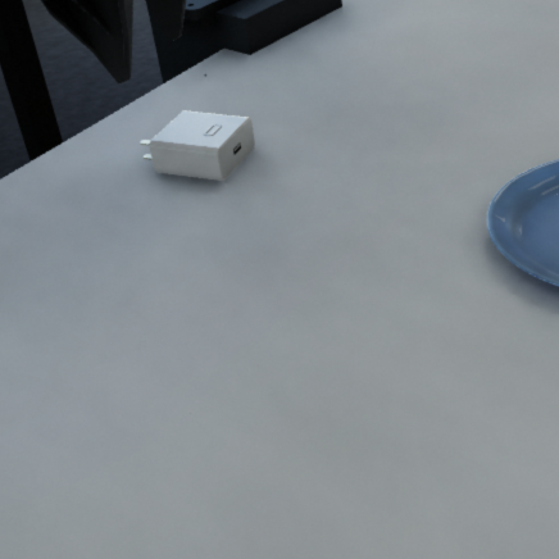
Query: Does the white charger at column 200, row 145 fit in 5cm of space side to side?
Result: no
